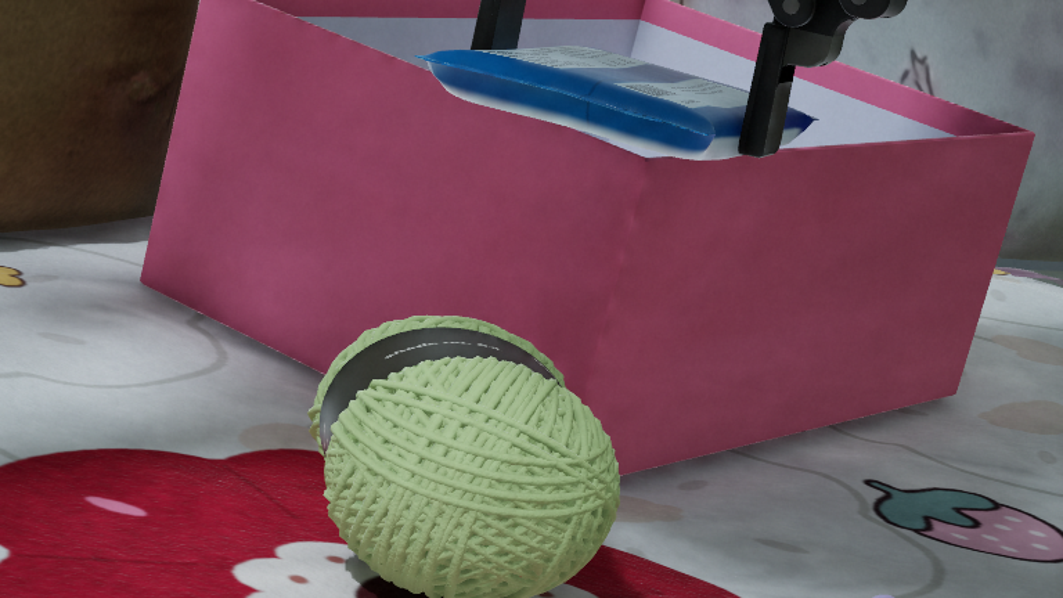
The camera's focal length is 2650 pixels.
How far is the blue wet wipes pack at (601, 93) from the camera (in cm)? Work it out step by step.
Actual size ≈ 8.6 cm
Edges: (445, 51), (741, 131)
Size in pixels = sqrt((741 - 445)^2 + (131 - 51)^2) = 307 px
Distance from the camera = focal length * actual size / size in pixels = 2650 * 8.6 / 307 = 74.2 cm
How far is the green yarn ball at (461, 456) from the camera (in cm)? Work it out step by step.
Actual size ≈ 7.8 cm
Edges: (323, 456), (615, 456)
Size in pixels = 615 - 323 = 292 px
Distance from the camera = focal length * actual size / size in pixels = 2650 * 7.8 / 292 = 70.8 cm
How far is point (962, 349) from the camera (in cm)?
107.4
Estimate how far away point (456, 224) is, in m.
0.873
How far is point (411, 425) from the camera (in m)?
0.689
